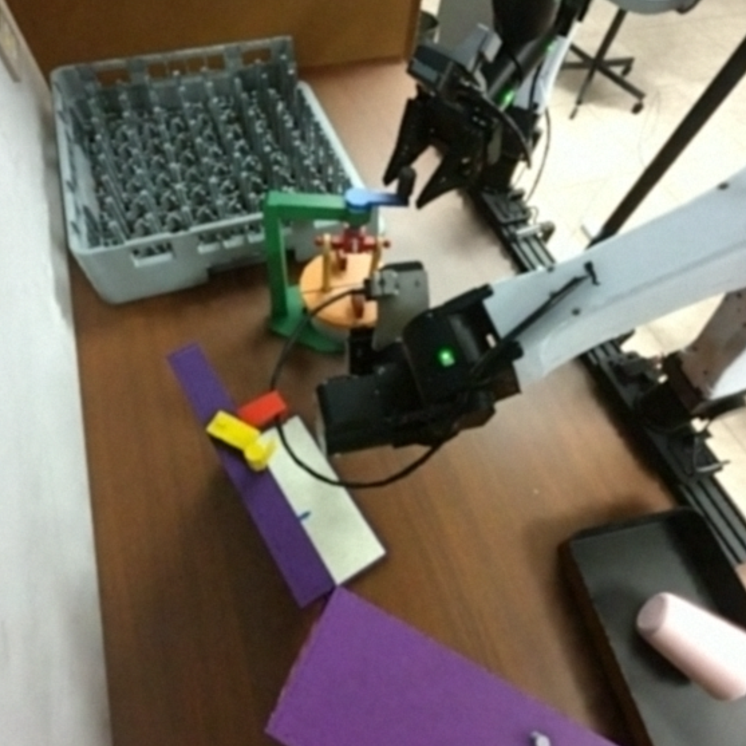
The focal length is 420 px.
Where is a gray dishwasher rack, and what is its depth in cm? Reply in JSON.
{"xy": [193, 107], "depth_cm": 88.3}
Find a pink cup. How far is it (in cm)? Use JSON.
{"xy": [698, 656], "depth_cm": 43.9}
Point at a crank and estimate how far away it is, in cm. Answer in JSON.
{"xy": [359, 200], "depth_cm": 48.4}
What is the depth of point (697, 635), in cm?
44.3
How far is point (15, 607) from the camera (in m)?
0.353
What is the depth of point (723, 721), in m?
0.464
